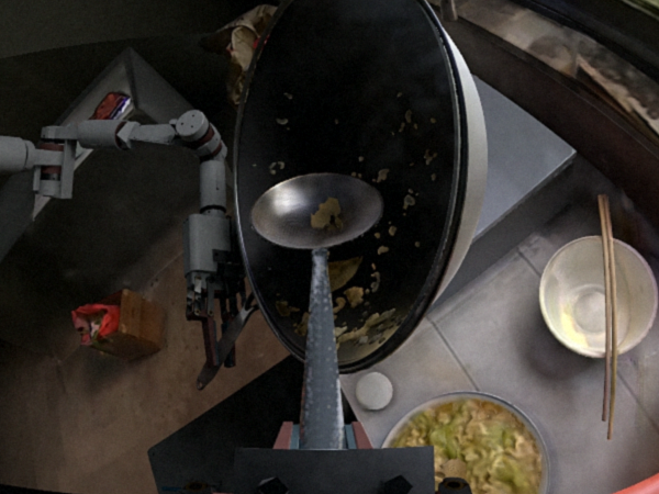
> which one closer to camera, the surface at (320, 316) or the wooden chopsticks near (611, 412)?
surface at (320, 316)
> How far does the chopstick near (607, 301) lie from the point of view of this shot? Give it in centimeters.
36.4
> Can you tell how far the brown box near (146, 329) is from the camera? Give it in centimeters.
165.8
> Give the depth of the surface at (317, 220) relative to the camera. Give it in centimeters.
41.7
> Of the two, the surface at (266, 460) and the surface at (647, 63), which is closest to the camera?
surface at (266, 460)
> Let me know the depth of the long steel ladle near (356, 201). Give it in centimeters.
43.1
